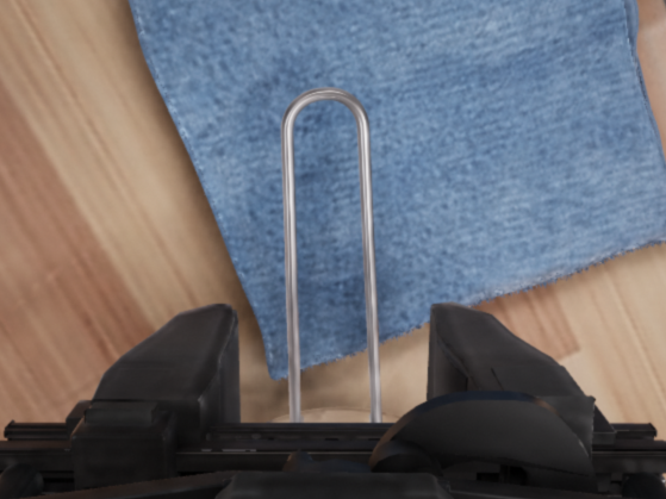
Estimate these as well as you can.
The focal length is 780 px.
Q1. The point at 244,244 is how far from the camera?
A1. Estimated at 17.2 cm.

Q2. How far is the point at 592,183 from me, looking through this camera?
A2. I'd estimate 17.5 cm.

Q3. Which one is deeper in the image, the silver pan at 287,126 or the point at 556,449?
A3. Probably the silver pan at 287,126.

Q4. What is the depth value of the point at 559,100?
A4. Estimated at 17.1 cm.

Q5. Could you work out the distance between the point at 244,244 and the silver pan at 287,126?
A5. approx 3.3 cm

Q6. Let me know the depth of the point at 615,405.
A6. 19.6 cm from the camera.

